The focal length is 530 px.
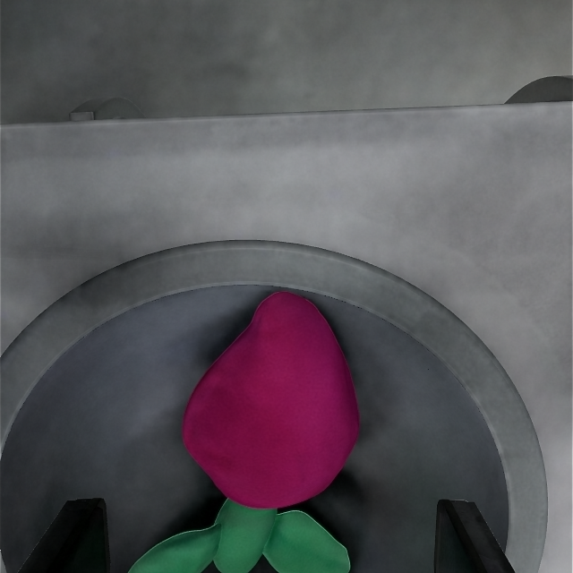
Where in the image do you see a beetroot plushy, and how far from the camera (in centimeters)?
(270, 453), 16.2 centimeters

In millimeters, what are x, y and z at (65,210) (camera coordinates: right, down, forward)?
(-54, -18, 128)

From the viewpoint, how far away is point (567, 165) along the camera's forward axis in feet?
0.41

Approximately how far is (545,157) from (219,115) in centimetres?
7.8

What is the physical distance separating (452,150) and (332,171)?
0.095 feet

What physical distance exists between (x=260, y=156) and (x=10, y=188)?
0.06 metres

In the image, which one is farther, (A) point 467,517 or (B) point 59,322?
(B) point 59,322

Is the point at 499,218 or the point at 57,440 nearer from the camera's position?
the point at 499,218

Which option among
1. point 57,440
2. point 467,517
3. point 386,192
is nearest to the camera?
point 467,517

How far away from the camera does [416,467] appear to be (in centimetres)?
19.0

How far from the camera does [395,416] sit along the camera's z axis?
192 mm

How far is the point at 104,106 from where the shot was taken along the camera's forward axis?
0.25 metres

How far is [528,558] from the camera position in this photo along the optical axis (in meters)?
0.15

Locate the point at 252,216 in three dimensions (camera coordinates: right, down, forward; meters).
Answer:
(-0.008, -0.017, 0.129)

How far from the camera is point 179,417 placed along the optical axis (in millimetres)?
205

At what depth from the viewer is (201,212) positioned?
0.421ft

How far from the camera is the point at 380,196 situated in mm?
128
